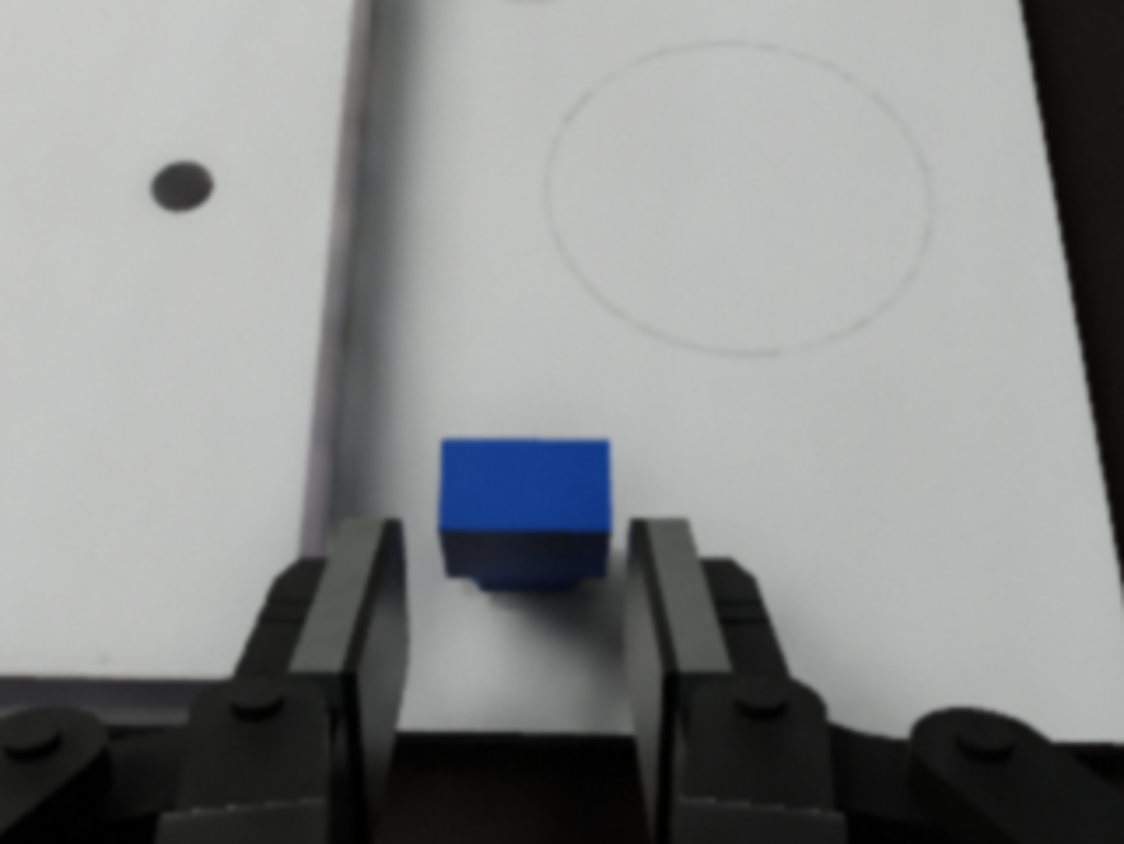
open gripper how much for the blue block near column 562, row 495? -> Around 2.1 cm.
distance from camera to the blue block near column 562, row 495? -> Around 15.8 cm.
